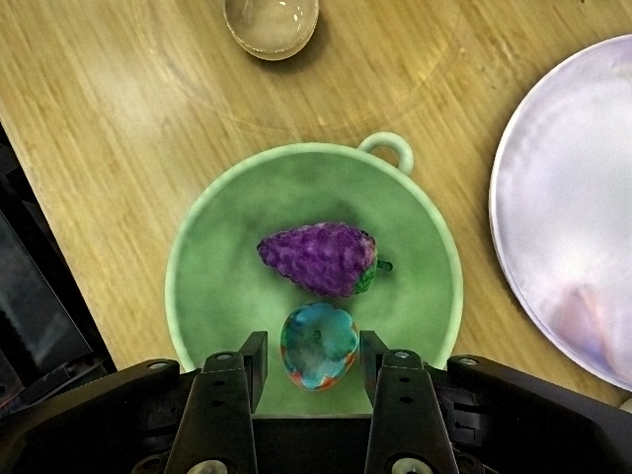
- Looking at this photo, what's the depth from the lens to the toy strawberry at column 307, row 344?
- 5.5 in.
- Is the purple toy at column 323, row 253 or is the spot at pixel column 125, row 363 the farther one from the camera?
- The spot at pixel column 125, row 363.
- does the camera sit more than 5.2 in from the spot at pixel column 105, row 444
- No.
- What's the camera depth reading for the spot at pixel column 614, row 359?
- 7.4 in.
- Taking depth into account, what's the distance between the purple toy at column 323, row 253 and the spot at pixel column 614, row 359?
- 8.7 in.
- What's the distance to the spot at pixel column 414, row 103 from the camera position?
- 8.0 in.
